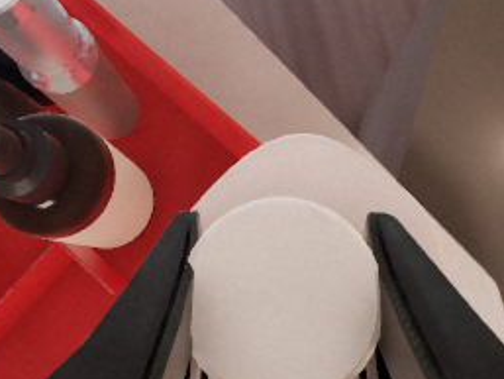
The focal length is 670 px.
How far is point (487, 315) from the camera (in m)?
0.44
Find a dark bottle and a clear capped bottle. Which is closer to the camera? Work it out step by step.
Dark bottle: pixel (83, 205), depth ≈ 21.6 cm
Clear capped bottle: pixel (93, 99), depth ≈ 26.5 cm
Compare the depths: 21.6 < 26.5
Closer to the camera: dark bottle
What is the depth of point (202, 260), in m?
0.08
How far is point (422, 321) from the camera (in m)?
0.07
